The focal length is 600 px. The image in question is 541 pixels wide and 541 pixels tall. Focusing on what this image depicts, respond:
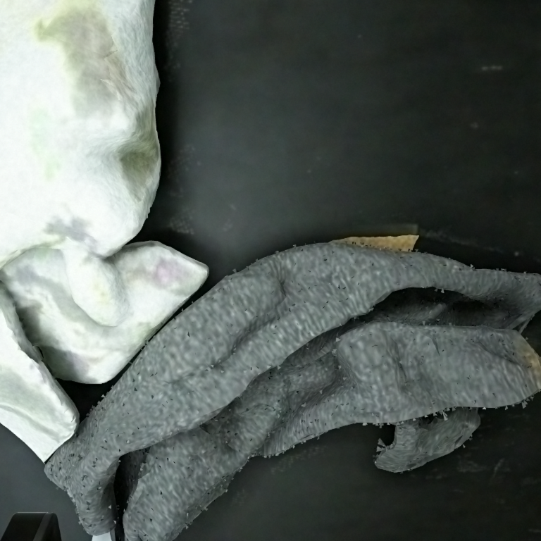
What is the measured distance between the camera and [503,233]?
0.270m

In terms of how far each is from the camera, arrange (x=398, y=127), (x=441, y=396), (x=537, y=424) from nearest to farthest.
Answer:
1. (x=441, y=396)
2. (x=398, y=127)
3. (x=537, y=424)

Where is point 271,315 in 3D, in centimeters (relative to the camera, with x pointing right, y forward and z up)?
(0.0, 24.5, -1.8)

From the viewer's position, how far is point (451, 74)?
10.11 inches

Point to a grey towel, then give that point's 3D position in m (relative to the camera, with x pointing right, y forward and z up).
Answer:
(324,358), at (0.023, 0.261, -0.038)

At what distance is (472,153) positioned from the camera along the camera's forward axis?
26.3 centimetres

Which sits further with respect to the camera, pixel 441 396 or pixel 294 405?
pixel 294 405

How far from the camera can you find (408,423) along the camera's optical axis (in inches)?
9.57

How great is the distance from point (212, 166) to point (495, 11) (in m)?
0.136

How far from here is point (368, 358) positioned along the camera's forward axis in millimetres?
235

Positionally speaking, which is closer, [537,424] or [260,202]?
[260,202]

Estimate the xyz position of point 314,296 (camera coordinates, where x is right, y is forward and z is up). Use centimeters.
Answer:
(1.8, 24.1, -1.1)

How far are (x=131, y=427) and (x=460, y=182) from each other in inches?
6.82

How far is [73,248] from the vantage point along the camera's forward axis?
227mm

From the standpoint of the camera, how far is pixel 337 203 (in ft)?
0.879

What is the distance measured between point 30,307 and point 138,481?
85mm

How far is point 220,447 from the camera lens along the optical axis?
261 mm

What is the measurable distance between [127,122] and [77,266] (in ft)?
0.193
